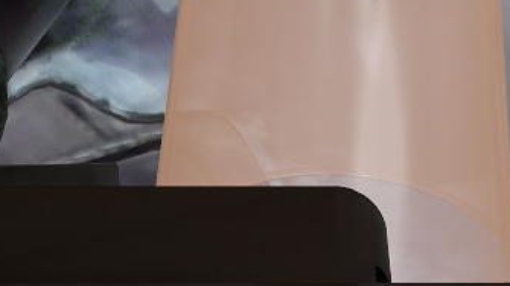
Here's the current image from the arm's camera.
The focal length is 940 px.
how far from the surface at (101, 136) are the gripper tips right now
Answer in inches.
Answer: The gap from the gripper tips to the surface at (101, 136) is around 4.8 inches.
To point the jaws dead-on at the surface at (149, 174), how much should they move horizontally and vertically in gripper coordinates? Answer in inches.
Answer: To center the surface at (149, 174) on the tool axis, the gripper moves 2.3 inches to the left and 1.3 inches down.
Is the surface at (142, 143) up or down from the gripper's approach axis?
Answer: In the gripper's own frame, the vertical direction toward the surface at (142, 143) is down.
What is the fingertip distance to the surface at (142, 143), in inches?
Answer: Measured from the fingertips, the surface at (142, 143) is 4.4 inches away.
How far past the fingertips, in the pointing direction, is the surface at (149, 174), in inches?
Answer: The forward distance from the fingertips along the tool axis to the surface at (149, 174) is 3.4 inches.
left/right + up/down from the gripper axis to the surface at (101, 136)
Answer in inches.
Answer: Aligning the claw with the surface at (101, 136) in the gripper's own frame takes 2.9 inches to the left and 0.9 inches down.
